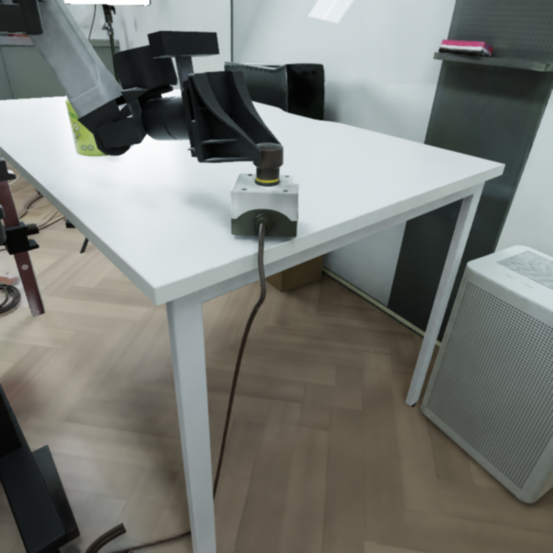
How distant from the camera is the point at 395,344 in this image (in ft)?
4.93

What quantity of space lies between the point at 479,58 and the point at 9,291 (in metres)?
1.76

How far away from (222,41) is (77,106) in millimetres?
1801

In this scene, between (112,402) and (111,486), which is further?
(112,402)

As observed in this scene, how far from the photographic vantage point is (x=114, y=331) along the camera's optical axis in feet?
4.88

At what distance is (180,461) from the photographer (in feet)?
3.50

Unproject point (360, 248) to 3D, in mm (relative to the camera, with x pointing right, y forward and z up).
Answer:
(334, 1690, 110)

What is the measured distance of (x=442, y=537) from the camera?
94.0 cm

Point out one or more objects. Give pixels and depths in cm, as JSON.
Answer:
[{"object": "emergency stop button box", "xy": [256, 201], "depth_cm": 50.4}, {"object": "magenta rectangular block", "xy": [472, 48], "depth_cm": 108.5}]

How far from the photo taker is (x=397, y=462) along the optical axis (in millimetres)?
1096

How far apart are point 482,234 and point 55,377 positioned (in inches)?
53.21

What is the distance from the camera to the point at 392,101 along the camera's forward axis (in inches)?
54.47

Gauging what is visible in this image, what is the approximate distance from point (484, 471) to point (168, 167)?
1.06m

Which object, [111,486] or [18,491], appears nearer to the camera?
[18,491]

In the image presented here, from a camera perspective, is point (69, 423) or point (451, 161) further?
point (69, 423)

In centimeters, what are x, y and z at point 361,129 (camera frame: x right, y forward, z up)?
(22.5, 112.0, 38.7)

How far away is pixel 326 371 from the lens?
4.489ft

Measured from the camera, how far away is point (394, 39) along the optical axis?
4.318ft
